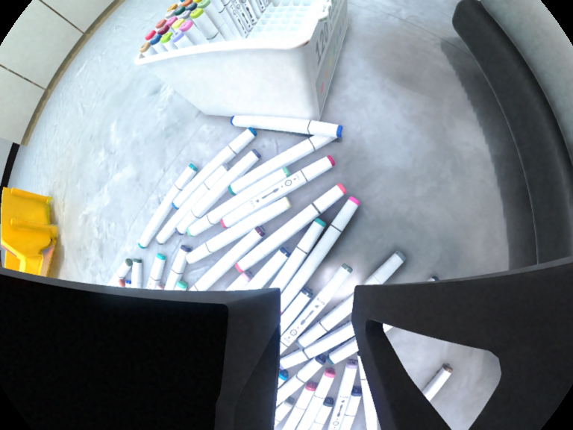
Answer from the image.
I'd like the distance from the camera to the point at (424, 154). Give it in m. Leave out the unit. 0.235
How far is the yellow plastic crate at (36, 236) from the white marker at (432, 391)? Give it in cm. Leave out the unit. 84.4
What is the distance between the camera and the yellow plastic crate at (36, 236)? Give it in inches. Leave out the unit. 13.0
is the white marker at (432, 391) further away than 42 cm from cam nope
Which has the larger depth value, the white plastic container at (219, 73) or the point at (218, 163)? point at (218, 163)
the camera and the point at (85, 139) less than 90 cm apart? yep
